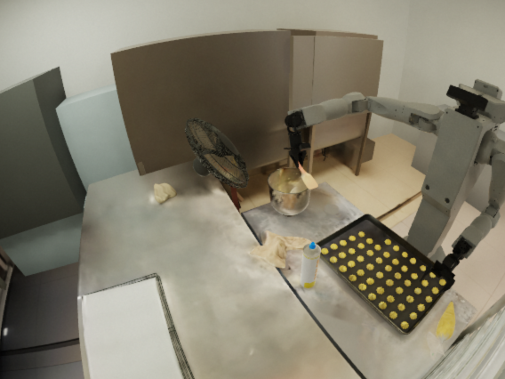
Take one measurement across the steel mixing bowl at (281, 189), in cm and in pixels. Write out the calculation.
Real size ≈ 26.1 cm
Opposite edges: (276, 170), (299, 212)
Size in pixels = √((299 − 276)² + (212 − 170)²) = 48 px
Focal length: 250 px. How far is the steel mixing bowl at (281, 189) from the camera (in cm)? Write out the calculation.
Depth = focal length × real size / size in pixels = 250 × 26.1 / 48 = 135.9 cm
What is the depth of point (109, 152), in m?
1.777
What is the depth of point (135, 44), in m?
1.763
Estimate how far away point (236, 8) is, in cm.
205.8
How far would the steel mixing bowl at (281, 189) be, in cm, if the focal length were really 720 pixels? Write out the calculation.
Depth = focal length × real size / size in pixels = 720 × 26.1 / 48 = 391.5 cm
